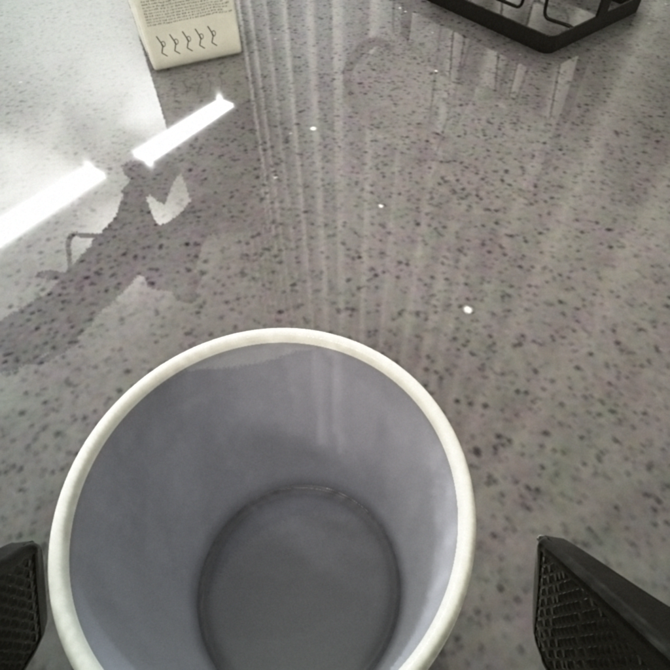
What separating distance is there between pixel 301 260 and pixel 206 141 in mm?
129

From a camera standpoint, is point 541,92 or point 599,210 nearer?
point 599,210

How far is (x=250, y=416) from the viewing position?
151mm

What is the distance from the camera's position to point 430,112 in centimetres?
35.6

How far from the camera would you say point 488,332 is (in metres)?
0.24

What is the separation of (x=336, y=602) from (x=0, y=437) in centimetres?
15.5

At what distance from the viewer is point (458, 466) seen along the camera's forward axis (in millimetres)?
104

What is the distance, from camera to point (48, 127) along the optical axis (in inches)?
13.97

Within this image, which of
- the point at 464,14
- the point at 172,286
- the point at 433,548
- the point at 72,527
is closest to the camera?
the point at 72,527

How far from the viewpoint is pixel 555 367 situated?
232 millimetres

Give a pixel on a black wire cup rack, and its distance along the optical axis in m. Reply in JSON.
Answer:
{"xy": [625, 7], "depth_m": 0.424}

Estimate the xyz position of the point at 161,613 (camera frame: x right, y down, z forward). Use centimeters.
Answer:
(-4.7, 7.5, 13.9)

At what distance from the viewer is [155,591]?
0.14m

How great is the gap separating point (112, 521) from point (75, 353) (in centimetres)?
14.6

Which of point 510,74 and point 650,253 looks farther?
point 510,74

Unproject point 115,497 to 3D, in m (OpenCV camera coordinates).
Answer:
(-0.051, 0.037, 0.119)

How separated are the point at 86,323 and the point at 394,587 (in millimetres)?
186

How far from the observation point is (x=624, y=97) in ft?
1.19
